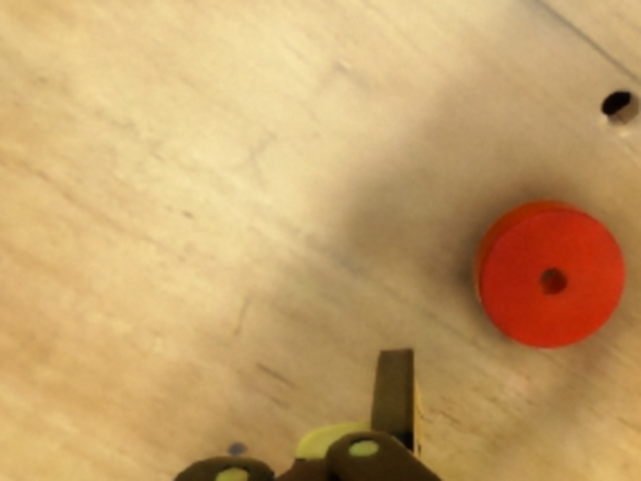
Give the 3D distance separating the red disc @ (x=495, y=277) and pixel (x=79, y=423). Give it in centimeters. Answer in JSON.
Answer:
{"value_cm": 11.5}
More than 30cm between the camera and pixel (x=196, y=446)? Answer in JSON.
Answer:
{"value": false}
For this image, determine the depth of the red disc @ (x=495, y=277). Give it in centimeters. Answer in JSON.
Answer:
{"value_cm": 18.9}
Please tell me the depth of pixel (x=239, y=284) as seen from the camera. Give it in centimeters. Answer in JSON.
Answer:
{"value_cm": 20.5}
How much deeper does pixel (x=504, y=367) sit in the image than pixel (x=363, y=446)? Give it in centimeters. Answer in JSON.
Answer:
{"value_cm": 8.9}
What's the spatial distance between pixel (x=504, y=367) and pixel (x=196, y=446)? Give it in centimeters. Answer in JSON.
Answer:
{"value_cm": 8.4}
